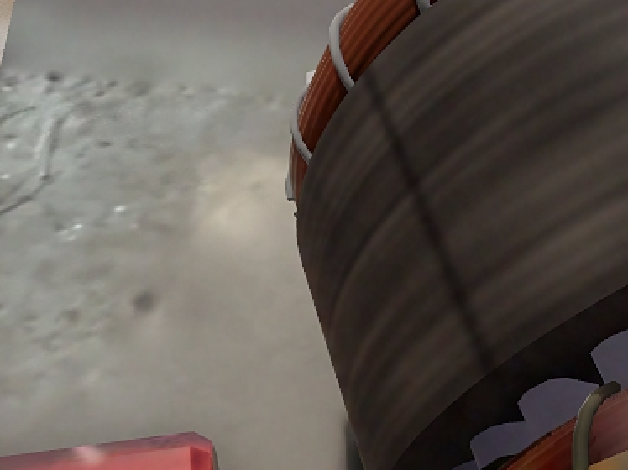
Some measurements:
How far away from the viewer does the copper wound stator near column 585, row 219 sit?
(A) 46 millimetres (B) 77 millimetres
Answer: (B)
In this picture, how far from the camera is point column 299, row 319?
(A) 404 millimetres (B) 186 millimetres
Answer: (B)
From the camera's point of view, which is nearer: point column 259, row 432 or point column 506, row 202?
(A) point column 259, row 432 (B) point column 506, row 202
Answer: (B)
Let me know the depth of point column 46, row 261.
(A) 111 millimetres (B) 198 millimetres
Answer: (B)
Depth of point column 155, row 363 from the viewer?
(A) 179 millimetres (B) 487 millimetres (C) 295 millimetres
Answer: (A)
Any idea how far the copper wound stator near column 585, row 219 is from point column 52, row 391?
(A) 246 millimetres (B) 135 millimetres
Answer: (B)
